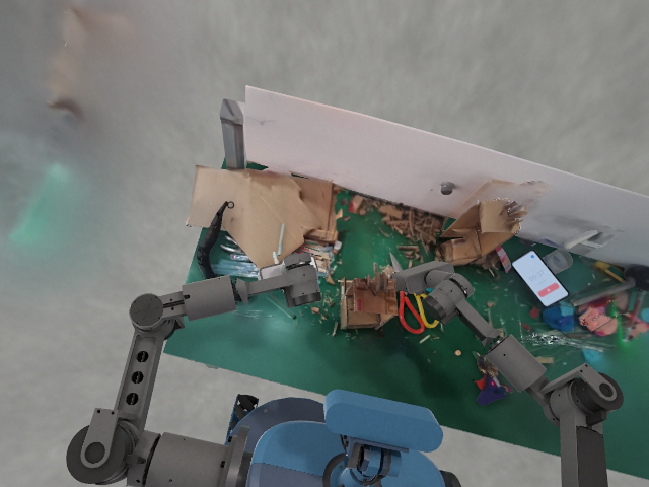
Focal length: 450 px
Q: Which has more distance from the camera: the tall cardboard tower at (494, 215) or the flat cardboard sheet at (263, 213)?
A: the flat cardboard sheet
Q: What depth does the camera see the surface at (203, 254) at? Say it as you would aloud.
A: one hundred twenty-five centimetres
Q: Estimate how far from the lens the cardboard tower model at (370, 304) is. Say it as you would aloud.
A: one hundred seven centimetres
